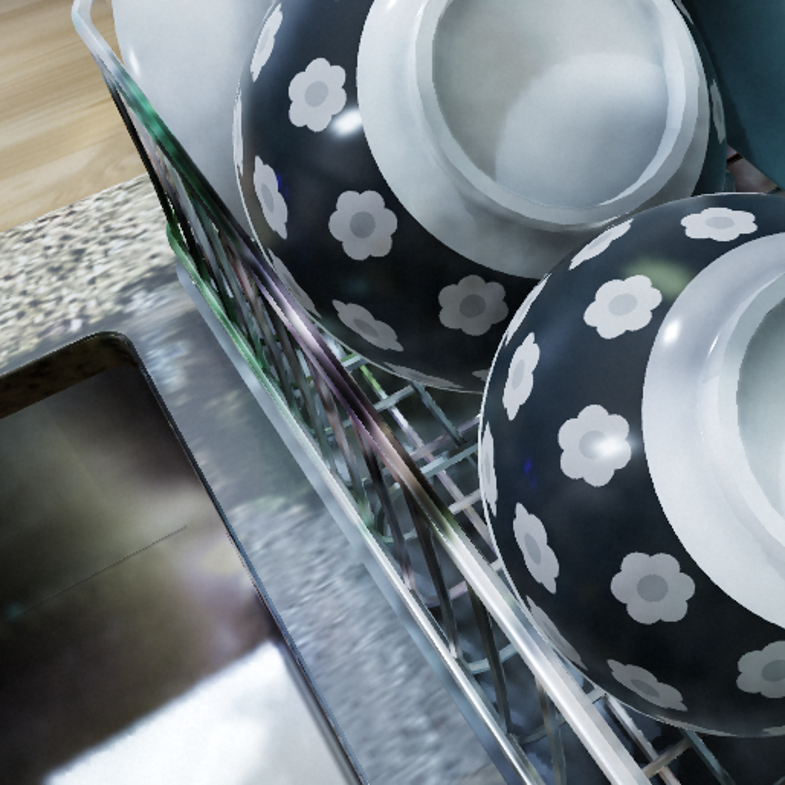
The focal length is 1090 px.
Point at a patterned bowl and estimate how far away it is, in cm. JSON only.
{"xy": [659, 394], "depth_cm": 22.1}
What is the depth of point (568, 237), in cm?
28.0
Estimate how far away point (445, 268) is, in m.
0.28
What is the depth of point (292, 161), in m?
0.28
